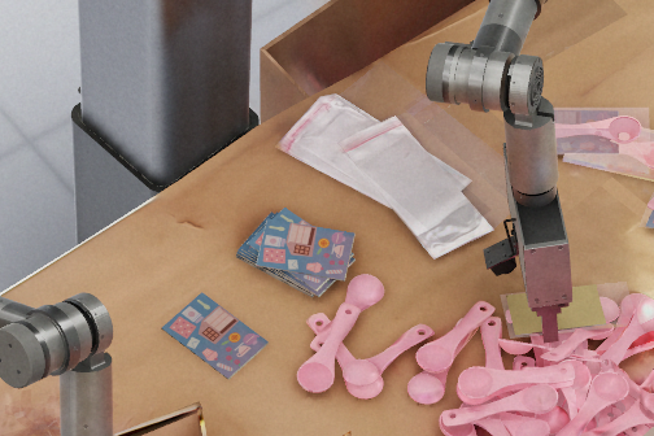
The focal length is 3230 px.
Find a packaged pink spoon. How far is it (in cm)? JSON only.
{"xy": [627, 168], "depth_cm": 338.4}
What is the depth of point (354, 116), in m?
3.423
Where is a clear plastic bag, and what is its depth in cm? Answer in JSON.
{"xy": [402, 173], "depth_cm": 337.3}
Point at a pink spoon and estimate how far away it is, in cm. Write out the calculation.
Position in the image: (541, 399)
Edges: (442, 412), (557, 396)
Apparent size = √((557 − 442)² + (412 − 396)²) = 116 px
Physical size ≈ 11.4 cm
Distance = focal length × physical size / apparent size = 3230 × 11.4 / 116 = 317.4 cm
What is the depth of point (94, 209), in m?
3.708
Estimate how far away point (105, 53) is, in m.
3.473
